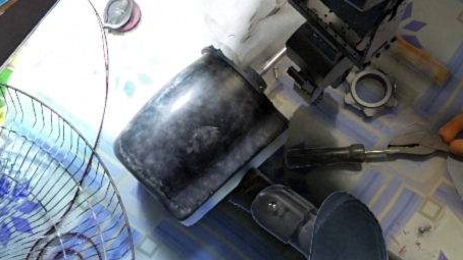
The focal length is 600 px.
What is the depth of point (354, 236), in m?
0.592
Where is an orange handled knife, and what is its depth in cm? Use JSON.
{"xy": [433, 68], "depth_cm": 72.8}
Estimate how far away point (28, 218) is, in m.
0.717
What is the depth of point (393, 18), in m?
0.480
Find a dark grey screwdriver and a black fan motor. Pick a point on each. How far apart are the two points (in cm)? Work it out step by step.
Dark grey screwdriver: pixel (309, 155), depth ≈ 70.5 cm
Black fan motor: pixel (199, 167), depth ≈ 62.1 cm
Offset in the image plane ≈ 12.6 cm
Depth offset = 70.5 - 62.1 = 8.4 cm
Distance = √(offset in the image plane² + depth offset²) = √(12.6² + 8.4²) = 15.1 cm
